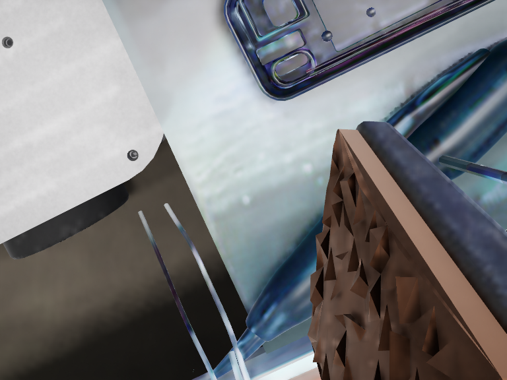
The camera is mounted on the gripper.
- Tell me the sideways distance I'd have to cover to line up with the spot at (323,97). [inches] Return JSON. Count right as positive.
- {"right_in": 3.5}
- Can you tell me the distance from the gripper's fingers to the spot at (205,135) in inches? Return JSON.
- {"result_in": 16.4}
- Measured only along the gripper's pointing direction, how far away from the fingertips is the spot at (464,30) in inches? Return JSON.
- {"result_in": 16.0}
- Approach-axis distance from fingertips to the spot at (323,97), please. [inches] Return JSON.
- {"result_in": 15.8}
